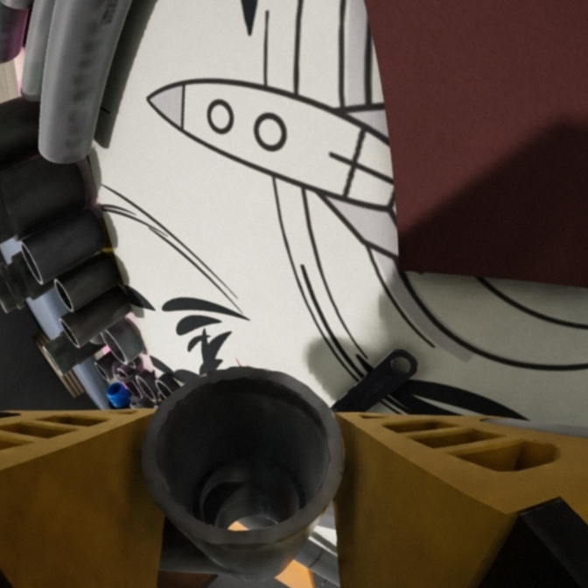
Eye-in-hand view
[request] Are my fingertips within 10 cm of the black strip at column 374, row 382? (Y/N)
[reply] Y
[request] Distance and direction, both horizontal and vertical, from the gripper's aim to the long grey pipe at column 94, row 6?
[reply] Roughly 4.6 cm to the left and 11.9 cm up.
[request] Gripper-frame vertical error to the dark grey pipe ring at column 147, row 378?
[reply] The TCP, moving up or down in gripper coordinates to center on the dark grey pipe ring at column 147, row 378, needs to go 5.1 cm down.
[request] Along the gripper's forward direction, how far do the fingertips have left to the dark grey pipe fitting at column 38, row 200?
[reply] 8.3 cm forward.
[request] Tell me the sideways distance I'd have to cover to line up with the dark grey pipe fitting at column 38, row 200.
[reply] That's 11.2 cm to the left.
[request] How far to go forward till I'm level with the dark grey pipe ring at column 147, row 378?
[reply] 16.3 cm along the approach axis.
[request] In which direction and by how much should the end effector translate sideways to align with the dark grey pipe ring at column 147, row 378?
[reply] My estimate is 8.5 cm to the left.
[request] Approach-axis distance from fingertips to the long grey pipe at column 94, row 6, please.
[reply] Roughly 0.9 cm ahead of the tips.
